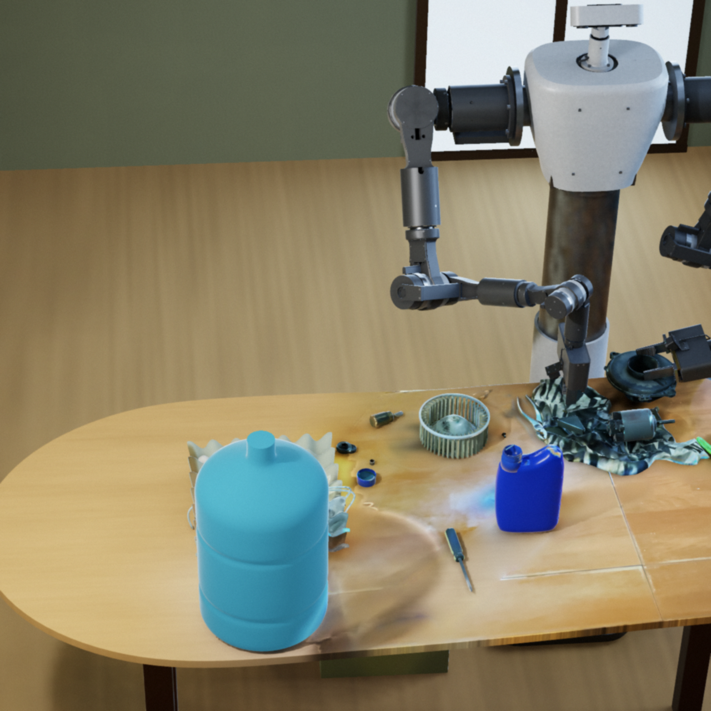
- Depth estimate for point (545, 456), please. [feet] A rough figure will do. Answer in a sentence.
- Point (545, 456) has a depth from the camera of 14 feet.
- Give me the depth of the grey blower wheel at pixel (451, 428). [feet] A rough figure will do. Answer in a sentence.
- The depth at the grey blower wheel at pixel (451, 428) is 15 feet.
- What's the camera's distance to point (39, 545) (feet)? A rough figure will do. Answer in a sentence.
- The distance from the camera to point (39, 545) comes out to 14 feet.
- I'd like the distance from the camera to point (515, 73). [feet] A rough figure will do. Answer in a sentence.
- Judging by eye, point (515, 73) is 15 feet from the camera.
- What is the depth value of the blue oil bottle at pixel (536, 496) (feet)? A rough figure will do. Answer in a sentence.
- The range from the camera to the blue oil bottle at pixel (536, 496) is 14 feet.
- Depth estimate for the large blue water jug at pixel (255, 507), please. [feet] A rough figure will do. Answer in a sentence.
- The large blue water jug at pixel (255, 507) lies at roughly 13 feet from the camera.
- I'd like the distance from the camera to point (497, 94). [feet] A rough figure will do. Answer in a sentence.
- Point (497, 94) lies at roughly 15 feet from the camera.
